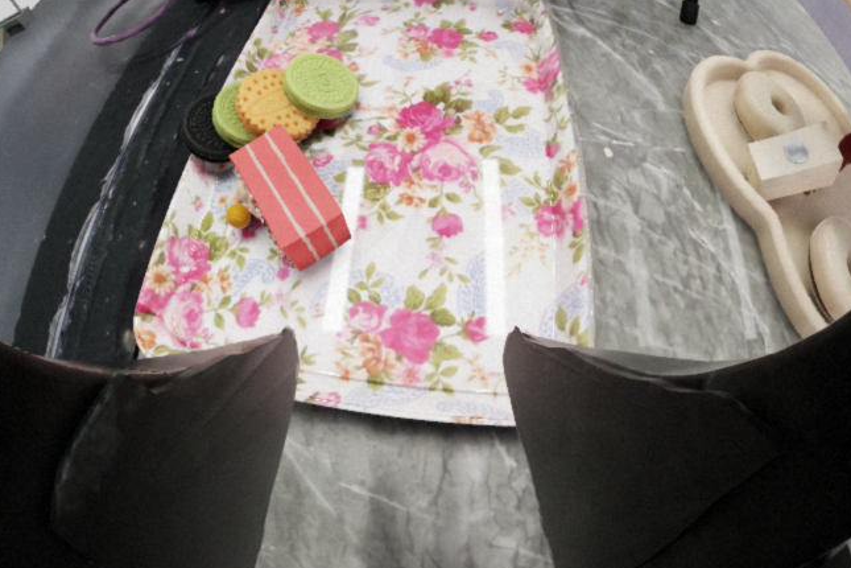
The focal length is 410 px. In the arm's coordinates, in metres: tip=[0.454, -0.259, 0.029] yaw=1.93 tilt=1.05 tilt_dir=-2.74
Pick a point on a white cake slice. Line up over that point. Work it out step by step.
White cake slice: pixel (787, 175)
Spot straight below the gripper: (412, 359)
Gap right in the picture ≈ 0.224 m
Gap up in the picture ≈ 0.073 m
Picture right, in the arm's axes = (cos(yaw), sin(yaw)) = (cos(1.93), sin(1.93)) = (-0.352, 0.936)
Picture up, in the arm's axes = (-sin(yaw), cos(yaw)) = (-0.936, -0.352)
Move = gap right × picture right + gap up × picture up = 0.224 × (-0.352, 0.936) + 0.073 × (-0.936, -0.352) = (-0.147, 0.184) m
Target = tip + move = (0.454, -0.259) + (-0.147, 0.184) = (0.307, -0.075) m
Length of the move = √((-0.147)² + 0.184²) = 0.236 m
Lined up before moving (within 0.02 m)? 0.236 ≥ 0.02, so no
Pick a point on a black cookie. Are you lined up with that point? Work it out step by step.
Black cookie: pixel (194, 134)
Spot straight below the gripper: (412, 359)
Gap right in the picture ≈ -0.119 m
Gap up in the picture ≈ 0.114 m
Picture right, in the arm's axes = (cos(yaw), sin(yaw)) = (cos(1.93), sin(1.93)) = (-0.352, 0.936)
Picture up, in the arm's axes = (-sin(yaw), cos(yaw)) = (-0.936, -0.352)
Move = gap right × picture right + gap up × picture up = -0.119 × (-0.352, 0.936) + 0.114 × (-0.936, -0.352) = (-0.065, -0.152) m
Target = tip + move = (0.454, -0.259) + (-0.065, -0.152) = (0.389, -0.411) m
Length of the move = √((-0.065)² + (-0.152)²) = 0.165 m
Lined up (within 0.02 m)? 0.165 ≥ 0.02, so no
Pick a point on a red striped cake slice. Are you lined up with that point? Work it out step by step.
Red striped cake slice: pixel (293, 197)
Spot straight below the gripper: (412, 359)
Gap right in the picture ≈ -0.053 m
Gap up in the picture ≈ 0.068 m
Picture right, in the arm's axes = (cos(yaw), sin(yaw)) = (cos(1.93), sin(1.93)) = (-0.352, 0.936)
Picture up, in the arm's axes = (-sin(yaw), cos(yaw)) = (-0.936, -0.352)
Move = gap right × picture right + gap up × picture up = -0.053 × (-0.352, 0.936) + 0.068 × (-0.936, -0.352) = (-0.045, -0.074) m
Target = tip + move = (0.454, -0.259) + (-0.045, -0.074) = (0.409, -0.333) m
Length of the move = √((-0.045)² + (-0.074)²) = 0.087 m
Lined up (within 0.02 m)? 0.087 ≥ 0.02, so no
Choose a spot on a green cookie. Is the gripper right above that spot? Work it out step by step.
Green cookie: pixel (314, 95)
Spot straight below the gripper: (412, 359)
Gap right in the picture ≈ -0.051 m
Gap up in the picture ≈ 0.137 m
Picture right, in the arm's axes = (cos(yaw), sin(yaw)) = (cos(1.93), sin(1.93)) = (-0.352, 0.936)
Picture up, in the arm's axes = (-sin(yaw), cos(yaw)) = (-0.936, -0.352)
Move = gap right × picture right + gap up × picture up = -0.051 × (-0.352, 0.936) + 0.137 × (-0.936, -0.352) = (-0.110, -0.096) m
Target = tip + move = (0.454, -0.259) + (-0.110, -0.096) = (0.344, -0.355) m
Length of the move = √((-0.110)² + (-0.096)²) = 0.146 m
Lined up (within 0.02 m)? 0.146 ≥ 0.02, so no
